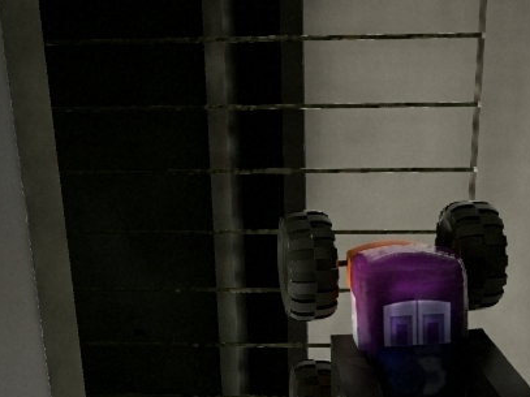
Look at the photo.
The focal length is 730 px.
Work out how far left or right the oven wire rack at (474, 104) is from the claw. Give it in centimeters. right by 4.5 centimetres
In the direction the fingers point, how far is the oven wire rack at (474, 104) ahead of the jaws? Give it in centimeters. 10.8 centimetres
